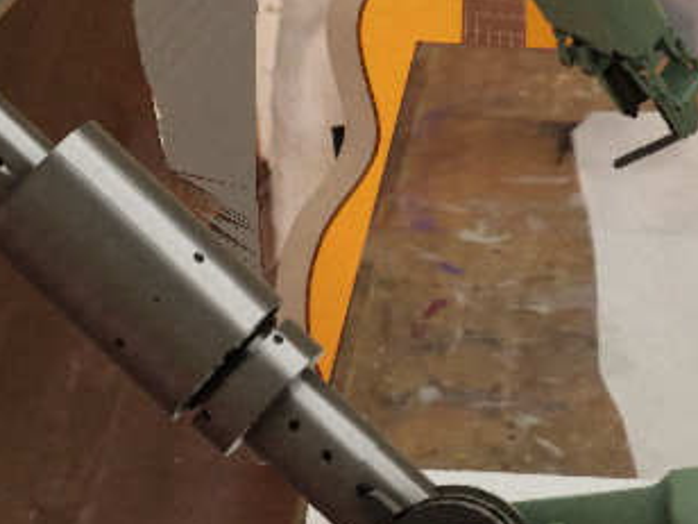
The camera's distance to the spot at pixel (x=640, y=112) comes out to 3.41 m.
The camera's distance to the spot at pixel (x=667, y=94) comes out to 3.26 m.
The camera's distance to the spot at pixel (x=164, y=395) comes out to 2.18 m.
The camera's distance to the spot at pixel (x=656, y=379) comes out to 3.06 m.
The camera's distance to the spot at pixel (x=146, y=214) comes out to 2.18 m.
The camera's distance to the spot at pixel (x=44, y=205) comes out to 2.17 m.
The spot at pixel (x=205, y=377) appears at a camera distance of 2.17 m.
